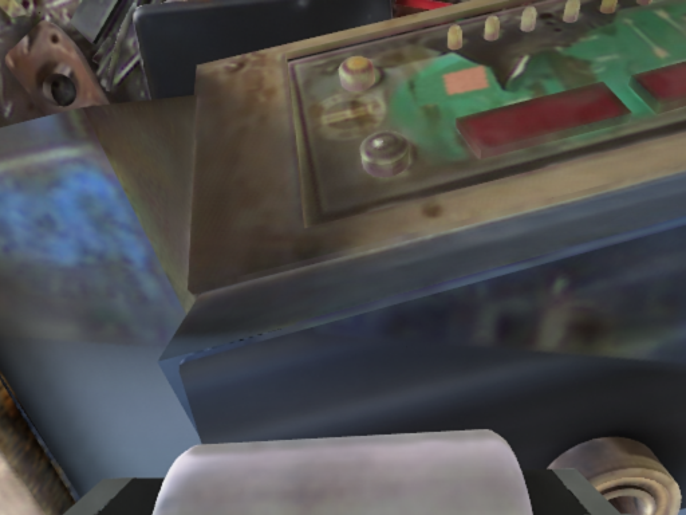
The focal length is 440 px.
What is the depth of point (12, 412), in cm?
12.2
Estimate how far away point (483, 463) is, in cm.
7.1
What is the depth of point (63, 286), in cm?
11.5
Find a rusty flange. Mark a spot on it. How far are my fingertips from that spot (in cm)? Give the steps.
Where the fingertips would meet: pixel (349, 505), depth ~ 8.5 cm
Rusty flange: pixel (40, 67), depth ~ 28.6 cm
Ahead = object depth - fingertip depth = 28.6 - 8.5 = 20.1 cm
Right of the fingertips ~ -22.1 cm
Down from the fingertips ~ -17.5 cm
Total distance = sqrt(ahead**2 + right**2 + down**2) = sqrt(20.1**2 + (-22.1)**2 + (-17.5)**2) = 34.6 cm
